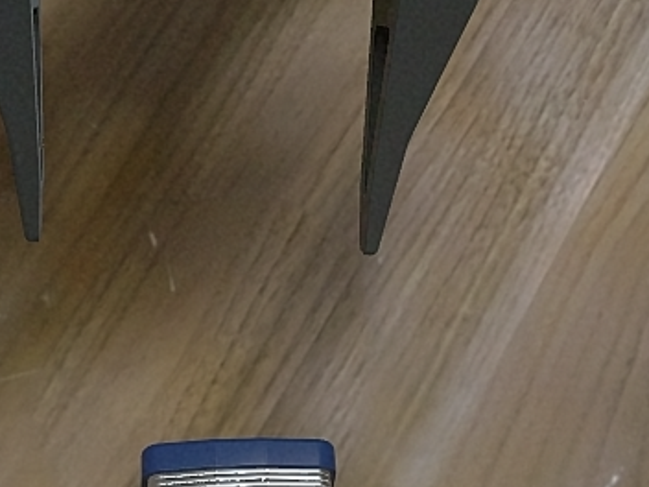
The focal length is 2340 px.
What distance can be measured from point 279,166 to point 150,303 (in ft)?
0.22

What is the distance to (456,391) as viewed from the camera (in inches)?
28.00

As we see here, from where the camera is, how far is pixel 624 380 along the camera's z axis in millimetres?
719

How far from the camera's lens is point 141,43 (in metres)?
0.78

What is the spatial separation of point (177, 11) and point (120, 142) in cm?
5.9

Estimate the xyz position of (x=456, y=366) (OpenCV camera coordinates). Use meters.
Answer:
(0.040, 0.038, 0.717)

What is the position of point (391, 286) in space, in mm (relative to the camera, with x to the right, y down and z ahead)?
(21, 14, 732)

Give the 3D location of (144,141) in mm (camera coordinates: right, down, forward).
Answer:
(-58, -33, 757)

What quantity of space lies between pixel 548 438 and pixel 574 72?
0.14m

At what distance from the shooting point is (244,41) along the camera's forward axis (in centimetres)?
78.5

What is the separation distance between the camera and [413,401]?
708 millimetres

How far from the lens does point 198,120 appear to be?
0.76m

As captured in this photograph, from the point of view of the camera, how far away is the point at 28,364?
2.311 feet

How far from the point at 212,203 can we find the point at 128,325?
2.11 inches

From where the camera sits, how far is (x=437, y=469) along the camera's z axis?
27.36 inches

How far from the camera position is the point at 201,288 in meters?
0.73
